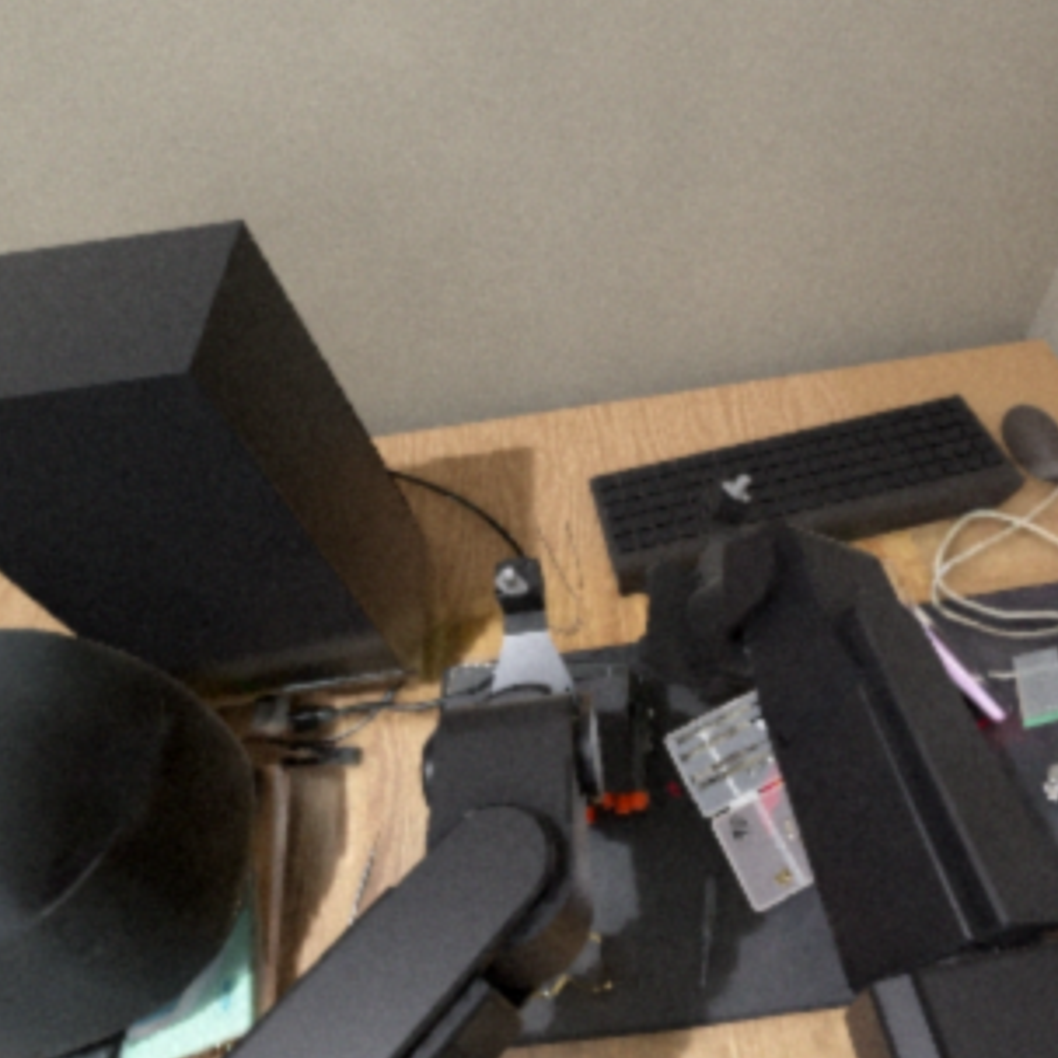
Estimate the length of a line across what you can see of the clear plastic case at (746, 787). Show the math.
True size ≈ 13.2 cm
Edge pixels: (708, 714), (799, 887)
Size in the image = √((799 - 708)² + (887 - 714)²) = 195 px
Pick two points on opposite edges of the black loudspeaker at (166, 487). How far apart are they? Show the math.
True size ≈ 24.2 cm
Edge pixels: (56, 620), (303, 322)
Size in the image = √((303 - 56)² + (620 - 322)²) = 387 px
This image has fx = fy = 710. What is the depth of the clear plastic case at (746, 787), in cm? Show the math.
Distance = focal length × true size / size in the image = 710 × 13.2 / 195 = 48.1 cm
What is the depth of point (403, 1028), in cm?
22.0
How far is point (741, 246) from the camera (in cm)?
65.2
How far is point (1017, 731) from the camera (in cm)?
50.9
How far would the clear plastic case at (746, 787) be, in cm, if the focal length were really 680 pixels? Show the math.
Distance = focal length × true size / size in the image = 680 × 13.2 / 195 = 46.0 cm
